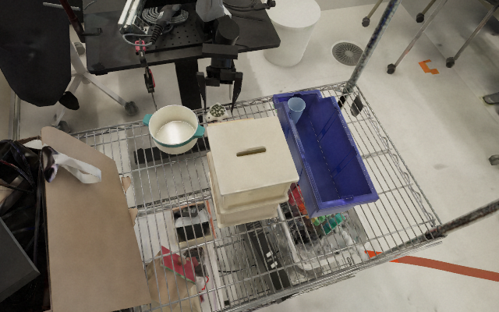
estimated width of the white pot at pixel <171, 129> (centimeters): 12.9
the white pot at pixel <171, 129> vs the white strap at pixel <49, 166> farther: white pot
